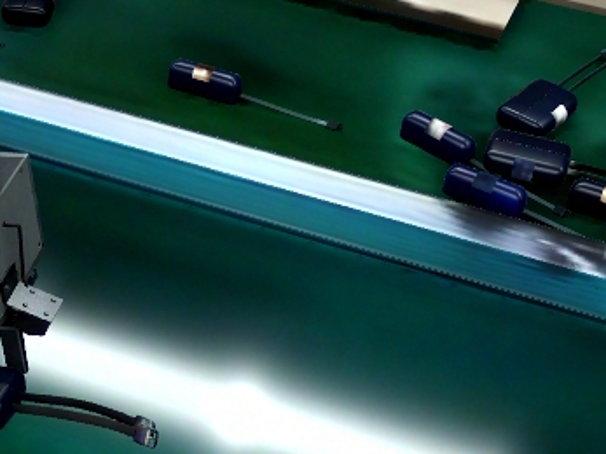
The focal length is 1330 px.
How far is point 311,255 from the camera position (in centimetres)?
133.9

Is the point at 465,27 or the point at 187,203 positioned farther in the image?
the point at 465,27

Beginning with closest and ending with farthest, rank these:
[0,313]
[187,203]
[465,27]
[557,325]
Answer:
1. [0,313]
2. [557,325]
3. [187,203]
4. [465,27]

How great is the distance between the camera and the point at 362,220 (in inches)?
53.98

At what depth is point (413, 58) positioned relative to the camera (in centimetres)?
161.1

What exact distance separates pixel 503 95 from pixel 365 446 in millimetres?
558

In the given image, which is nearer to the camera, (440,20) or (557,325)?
(557,325)

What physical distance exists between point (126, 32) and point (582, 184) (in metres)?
0.583

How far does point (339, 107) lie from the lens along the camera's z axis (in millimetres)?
1529

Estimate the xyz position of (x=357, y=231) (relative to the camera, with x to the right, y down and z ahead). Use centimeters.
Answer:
(5.5, 0.4, 135.8)

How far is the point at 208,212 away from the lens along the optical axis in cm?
138.0

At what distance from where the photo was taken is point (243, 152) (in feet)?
4.737

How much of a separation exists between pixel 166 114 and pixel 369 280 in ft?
1.108

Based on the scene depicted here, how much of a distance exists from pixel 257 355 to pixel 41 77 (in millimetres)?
500

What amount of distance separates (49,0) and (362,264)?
56.4 cm

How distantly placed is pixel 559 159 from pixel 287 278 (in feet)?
1.096

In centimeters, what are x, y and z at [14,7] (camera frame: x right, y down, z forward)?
(-34.9, -26.6, 160.1)

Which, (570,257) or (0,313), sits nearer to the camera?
(0,313)

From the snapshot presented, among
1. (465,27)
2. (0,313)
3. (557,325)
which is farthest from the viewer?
(465,27)

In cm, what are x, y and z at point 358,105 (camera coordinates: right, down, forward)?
(6.4, -13.9, 153.4)

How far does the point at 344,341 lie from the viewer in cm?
125.4

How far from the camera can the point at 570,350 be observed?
1.263 metres

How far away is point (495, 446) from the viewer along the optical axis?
117.1 centimetres
